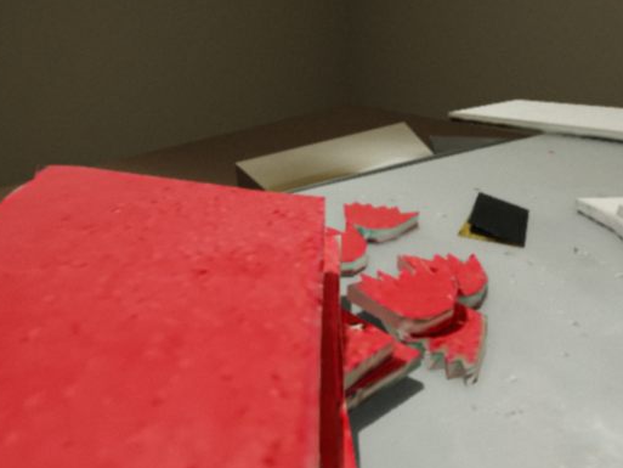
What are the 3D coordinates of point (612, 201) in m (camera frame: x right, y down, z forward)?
(0.238, -0.025, 0.372)

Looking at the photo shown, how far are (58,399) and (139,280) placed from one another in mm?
53

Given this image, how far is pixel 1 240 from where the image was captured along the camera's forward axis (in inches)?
7.18

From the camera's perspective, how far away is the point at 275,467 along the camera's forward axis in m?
0.086

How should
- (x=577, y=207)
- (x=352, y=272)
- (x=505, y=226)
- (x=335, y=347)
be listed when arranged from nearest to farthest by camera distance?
(x=335, y=347)
(x=352, y=272)
(x=505, y=226)
(x=577, y=207)

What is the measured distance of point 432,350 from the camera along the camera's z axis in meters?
0.224

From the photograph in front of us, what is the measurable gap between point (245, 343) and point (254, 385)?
0.016 m

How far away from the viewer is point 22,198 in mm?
224

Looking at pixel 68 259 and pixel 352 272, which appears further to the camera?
pixel 352 272

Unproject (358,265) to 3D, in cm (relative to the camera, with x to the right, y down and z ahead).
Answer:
(3.3, 2.3, 31.0)

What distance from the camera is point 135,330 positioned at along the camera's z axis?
125 mm

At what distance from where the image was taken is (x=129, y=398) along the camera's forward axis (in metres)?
0.102

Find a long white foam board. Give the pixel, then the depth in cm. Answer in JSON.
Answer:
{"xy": [526, 117], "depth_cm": 59.8}

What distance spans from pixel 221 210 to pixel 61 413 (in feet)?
0.381

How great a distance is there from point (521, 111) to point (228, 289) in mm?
602

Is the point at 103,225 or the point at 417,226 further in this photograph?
the point at 417,226

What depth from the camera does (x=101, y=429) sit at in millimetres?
94

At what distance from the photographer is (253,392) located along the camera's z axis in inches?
4.08
